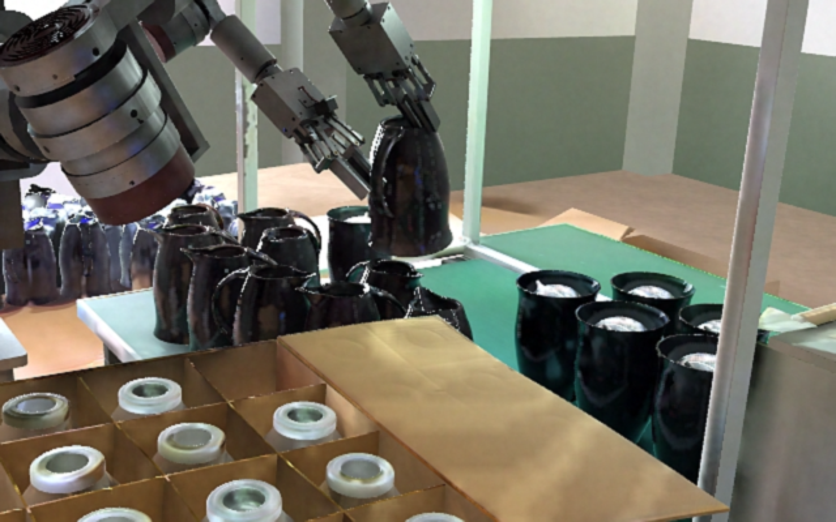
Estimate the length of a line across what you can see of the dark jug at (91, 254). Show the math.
True size: about 12.1 cm
Edge pixels: (59, 256), (109, 254)
Size in pixels = sqrt((109 - 59)^2 + (256 - 254)^2) = 50 px
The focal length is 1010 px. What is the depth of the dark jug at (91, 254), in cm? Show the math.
Distance = focal length * true size / size in pixels = 1010 * 12.1 / 50 = 244.4 cm
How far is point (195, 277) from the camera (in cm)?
162.0
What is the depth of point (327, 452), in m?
0.906
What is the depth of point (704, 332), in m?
1.391
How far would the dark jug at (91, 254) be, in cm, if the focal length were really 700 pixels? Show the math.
Distance = focal length * true size / size in pixels = 700 * 12.1 / 50 = 169.4 cm
